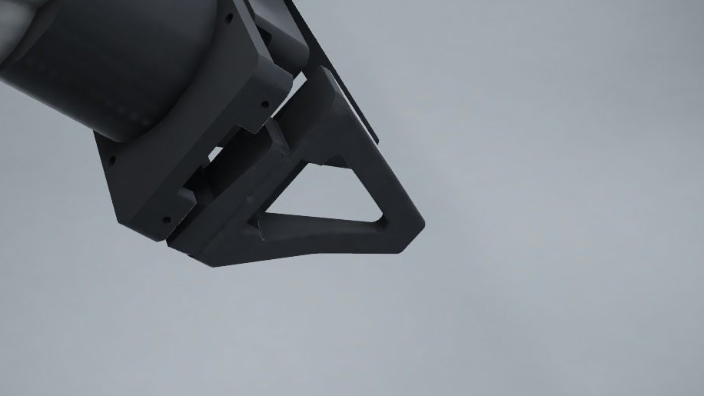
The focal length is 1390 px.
Operator: What is the depth value of the point at (309, 358)? Answer in feet. Digits only.
Robot: 5.0
Operator: Give the depth of the point at (137, 158) relative to the camera. Answer in feet. Digits only.
Robot: 1.3
Operator: how far the point at (247, 21) from the point at (682, 221)
Answer in feet. Digits only.
Robot: 4.5
Operator: Work out how far the point at (416, 277) is from the camera's viewpoint. Answer in feet. Digits only.
Robot: 5.4
Operator: Is the point at (597, 164) farther from the camera than the point at (247, 21)? (Y/N)
Robot: Y
